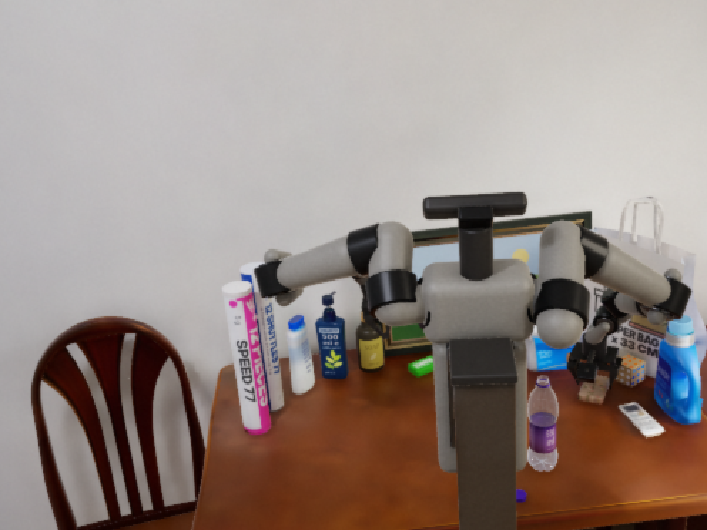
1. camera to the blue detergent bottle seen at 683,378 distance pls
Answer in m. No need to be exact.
~2.0 m.
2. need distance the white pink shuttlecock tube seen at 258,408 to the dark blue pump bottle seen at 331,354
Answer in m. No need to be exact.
~0.3 m.
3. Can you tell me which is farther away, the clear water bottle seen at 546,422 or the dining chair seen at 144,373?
The dining chair.
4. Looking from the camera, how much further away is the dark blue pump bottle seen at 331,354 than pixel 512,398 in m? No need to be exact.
~0.8 m.
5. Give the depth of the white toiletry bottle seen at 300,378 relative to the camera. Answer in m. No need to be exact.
~2.2 m.
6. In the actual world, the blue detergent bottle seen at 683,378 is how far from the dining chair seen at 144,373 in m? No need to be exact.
~1.3 m.
